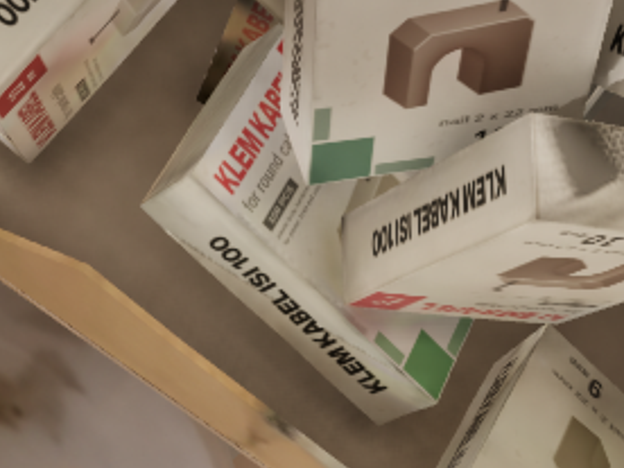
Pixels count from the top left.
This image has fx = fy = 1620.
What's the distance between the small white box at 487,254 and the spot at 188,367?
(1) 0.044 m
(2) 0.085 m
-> 2
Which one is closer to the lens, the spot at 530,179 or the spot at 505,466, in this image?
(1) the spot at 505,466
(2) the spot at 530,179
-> 2
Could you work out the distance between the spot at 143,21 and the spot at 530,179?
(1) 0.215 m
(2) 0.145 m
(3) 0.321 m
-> 2
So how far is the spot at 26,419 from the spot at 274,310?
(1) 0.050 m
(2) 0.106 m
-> 2
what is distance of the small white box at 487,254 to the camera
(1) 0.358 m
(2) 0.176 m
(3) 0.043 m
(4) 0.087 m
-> 1
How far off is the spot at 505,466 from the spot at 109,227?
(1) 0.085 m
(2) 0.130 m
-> 2
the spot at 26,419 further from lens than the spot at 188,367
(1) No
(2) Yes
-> 2
